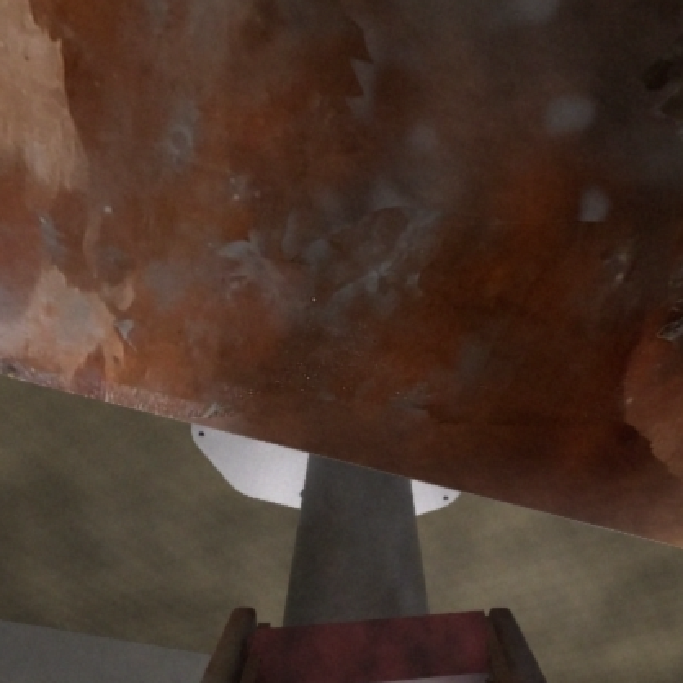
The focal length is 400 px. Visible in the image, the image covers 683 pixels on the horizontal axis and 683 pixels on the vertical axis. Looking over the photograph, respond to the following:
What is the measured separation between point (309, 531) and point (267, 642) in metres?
0.439

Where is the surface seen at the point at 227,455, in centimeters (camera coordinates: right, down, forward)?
(-22.8, 23.2, 83.3)

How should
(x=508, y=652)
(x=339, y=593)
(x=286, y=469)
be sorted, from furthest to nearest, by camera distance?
(x=286, y=469) > (x=339, y=593) > (x=508, y=652)

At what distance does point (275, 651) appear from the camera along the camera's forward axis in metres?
0.063

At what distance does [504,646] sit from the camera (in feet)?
0.198

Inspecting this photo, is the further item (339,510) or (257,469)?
(257,469)

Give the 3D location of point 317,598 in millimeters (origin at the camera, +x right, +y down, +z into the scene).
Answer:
(-22, 247, 388)

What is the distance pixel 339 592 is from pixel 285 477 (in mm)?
490

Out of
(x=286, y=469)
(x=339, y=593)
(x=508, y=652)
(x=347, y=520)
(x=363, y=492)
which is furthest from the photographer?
(x=286, y=469)

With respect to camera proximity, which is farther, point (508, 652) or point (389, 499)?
point (389, 499)

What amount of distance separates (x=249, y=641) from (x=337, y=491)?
0.450 meters

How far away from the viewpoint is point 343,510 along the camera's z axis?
0.466 m

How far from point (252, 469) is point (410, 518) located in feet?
1.479

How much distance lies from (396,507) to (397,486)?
0.037m

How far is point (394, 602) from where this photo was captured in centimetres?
38.1

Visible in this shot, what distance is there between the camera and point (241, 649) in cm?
6.2

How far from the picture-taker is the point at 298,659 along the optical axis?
2.43 inches

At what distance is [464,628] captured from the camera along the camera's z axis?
0.064m

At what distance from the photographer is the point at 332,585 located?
0.393 m

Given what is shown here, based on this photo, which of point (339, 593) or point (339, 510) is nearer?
point (339, 593)

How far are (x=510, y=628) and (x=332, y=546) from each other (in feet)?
1.335

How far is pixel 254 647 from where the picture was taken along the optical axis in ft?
0.208

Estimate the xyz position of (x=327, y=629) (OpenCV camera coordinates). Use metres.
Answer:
(-0.002, 0.046, 0.065)
